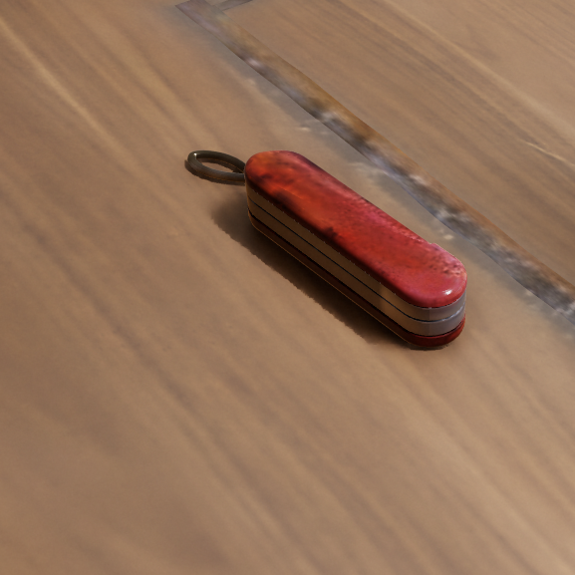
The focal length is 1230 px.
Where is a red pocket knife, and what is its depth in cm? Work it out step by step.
Location: (332, 235)
Opposite edges: (307, 266), (361, 195)
Apparent size = sqrt((361 - 307)**2 + (266 - 195)**2) = 89 px
Real size ~ 3.6 cm
Depth = focal length * real size / apparent size = 1230 * 3.6 / 89 = 49.8 cm
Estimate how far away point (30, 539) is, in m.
0.393
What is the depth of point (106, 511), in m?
0.402
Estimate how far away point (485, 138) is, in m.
0.563
